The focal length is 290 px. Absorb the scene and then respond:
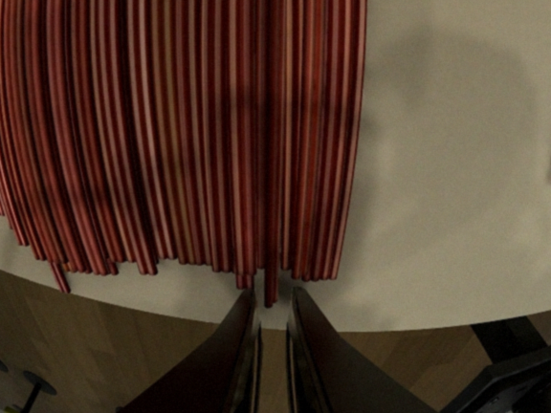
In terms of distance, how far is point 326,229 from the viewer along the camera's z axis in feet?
0.261

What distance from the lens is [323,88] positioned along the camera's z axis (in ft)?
0.212

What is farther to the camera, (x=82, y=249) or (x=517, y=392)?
(x=517, y=392)

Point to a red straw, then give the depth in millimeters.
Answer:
[274, 143], 67 millimeters

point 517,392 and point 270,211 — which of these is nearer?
point 270,211

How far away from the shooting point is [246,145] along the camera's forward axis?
62mm

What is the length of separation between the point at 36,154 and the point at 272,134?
6.5 centimetres

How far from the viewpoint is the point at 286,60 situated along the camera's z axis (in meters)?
0.061

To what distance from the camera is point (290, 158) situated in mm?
72

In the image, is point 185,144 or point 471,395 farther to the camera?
point 471,395

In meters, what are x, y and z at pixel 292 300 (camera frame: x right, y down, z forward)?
(0.005, 0.028, 0.085)

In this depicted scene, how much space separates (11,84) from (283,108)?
0.254 ft

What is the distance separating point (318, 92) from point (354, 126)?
0.042ft

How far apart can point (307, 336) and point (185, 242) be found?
0.040 m

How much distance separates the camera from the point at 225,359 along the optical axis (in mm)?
53

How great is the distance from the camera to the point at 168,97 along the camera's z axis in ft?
0.193

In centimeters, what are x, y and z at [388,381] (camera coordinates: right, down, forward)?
(2.0, 3.2, 4.4)

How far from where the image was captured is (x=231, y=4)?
0.159 feet
